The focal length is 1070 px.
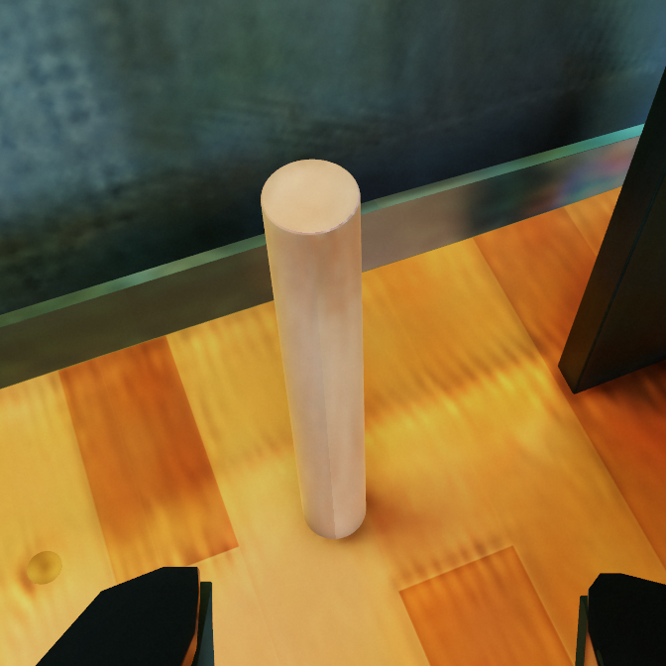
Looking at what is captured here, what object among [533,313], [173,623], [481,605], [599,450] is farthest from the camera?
[533,313]

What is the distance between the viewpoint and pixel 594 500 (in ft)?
0.850

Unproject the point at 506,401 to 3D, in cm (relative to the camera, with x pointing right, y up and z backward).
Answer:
(4.5, -1.8, -27.5)

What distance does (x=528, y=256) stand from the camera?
30.0 cm

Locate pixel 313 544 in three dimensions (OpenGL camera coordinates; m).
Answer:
(-0.004, -0.050, -0.256)

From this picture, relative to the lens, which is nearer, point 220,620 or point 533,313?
point 220,620

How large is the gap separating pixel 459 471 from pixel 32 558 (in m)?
0.103

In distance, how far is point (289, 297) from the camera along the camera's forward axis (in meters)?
0.174

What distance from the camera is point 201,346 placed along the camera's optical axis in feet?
0.942

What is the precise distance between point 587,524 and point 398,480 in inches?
1.83

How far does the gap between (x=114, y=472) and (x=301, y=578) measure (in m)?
0.054

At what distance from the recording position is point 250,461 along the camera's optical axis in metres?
0.268

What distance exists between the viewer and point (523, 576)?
249 millimetres

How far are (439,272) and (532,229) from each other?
3.1 cm

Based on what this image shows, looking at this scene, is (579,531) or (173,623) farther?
(579,531)

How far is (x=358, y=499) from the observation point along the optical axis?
24.3 cm

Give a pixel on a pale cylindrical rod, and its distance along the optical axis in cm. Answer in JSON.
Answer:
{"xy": [319, 300], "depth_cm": 17.3}

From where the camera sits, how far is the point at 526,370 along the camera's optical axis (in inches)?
11.01
